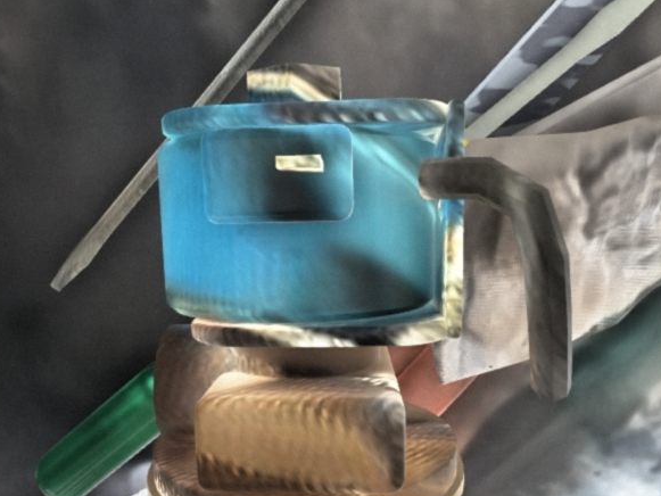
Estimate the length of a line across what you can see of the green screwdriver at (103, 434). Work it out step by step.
Actual span ~ 2.0 cm
Edge pixels: (88, 416), (126, 460)
Span in pixels = sqrt((126 - 88)**2 + (460 - 416)**2) = 58 px
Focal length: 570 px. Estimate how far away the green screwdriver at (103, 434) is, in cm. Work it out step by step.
Depth = focal length * actual span / span in pixels = 570 * 2.0 / 58 = 19.7 cm
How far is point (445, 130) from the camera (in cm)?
7.0
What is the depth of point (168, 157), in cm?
7.3
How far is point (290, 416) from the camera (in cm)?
6.8
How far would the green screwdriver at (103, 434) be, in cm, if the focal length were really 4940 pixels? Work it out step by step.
Depth = focal length * actual span / span in pixels = 4940 * 2.0 / 58 = 170.3 cm
